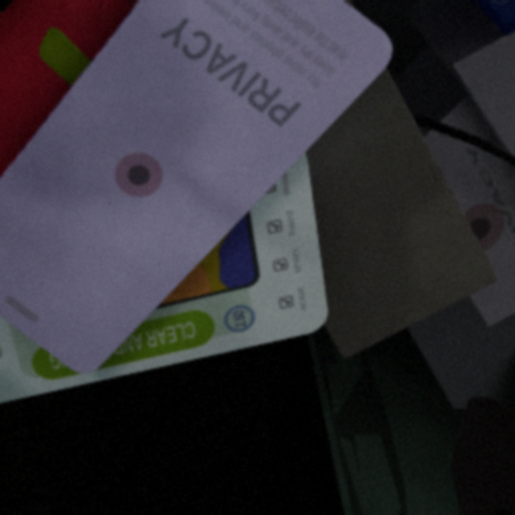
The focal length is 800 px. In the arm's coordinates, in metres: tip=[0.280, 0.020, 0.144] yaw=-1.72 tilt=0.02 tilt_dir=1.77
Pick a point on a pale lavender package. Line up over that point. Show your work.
Pale lavender package: pixel (118, 179)
Where the gripper would land: (167, 98)
Error right in the picture ≈ -0.014 m
Error up in the picture ≈ -0.026 m
Picture right, in the arm's axes = (cos(yaw), sin(yaw)) = (cos(-1.72), sin(-1.72)) = (-0.149, -0.989)
Picture up, in the arm's axes = (-sin(yaw), cos(yaw)) = (0.989, -0.149)
Move = error right × picture right + error up × picture up = -0.014 × (-0.149, -0.989) + (-0.026) × (0.989, -0.149) = (-0.024, 0.018) m
Target = tip + move = (0.280, 0.020) + (-0.024, 0.018) = (0.256, 0.038) m
Distance to move = √((-0.024)² + 0.018²) = 0.030 m
Lined up before moving (within 0.02 m)? 0.030 ≥ 0.02, so no
